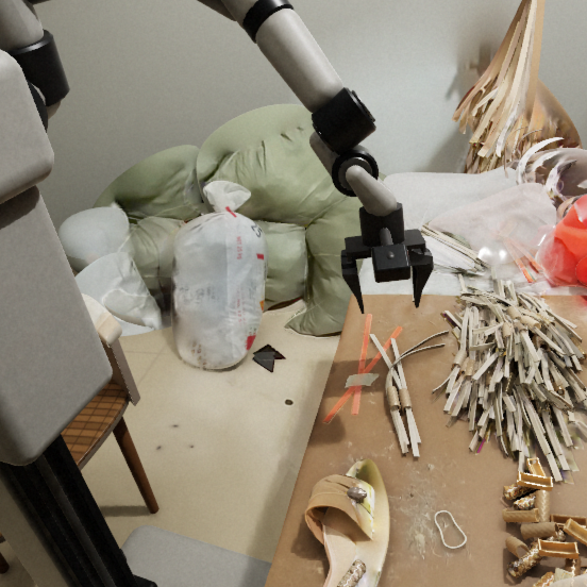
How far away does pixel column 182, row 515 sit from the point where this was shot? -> 152.1 cm.
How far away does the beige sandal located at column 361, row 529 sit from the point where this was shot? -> 58.7 cm.
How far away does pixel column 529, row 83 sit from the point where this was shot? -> 139.5 cm.
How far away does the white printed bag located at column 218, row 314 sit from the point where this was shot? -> 195.4 cm.
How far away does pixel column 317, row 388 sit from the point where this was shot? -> 186.8 cm.
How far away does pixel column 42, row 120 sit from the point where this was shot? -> 57.7 cm.
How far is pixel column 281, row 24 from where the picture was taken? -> 66.4 cm.
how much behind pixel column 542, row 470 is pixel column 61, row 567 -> 22.1 cm.
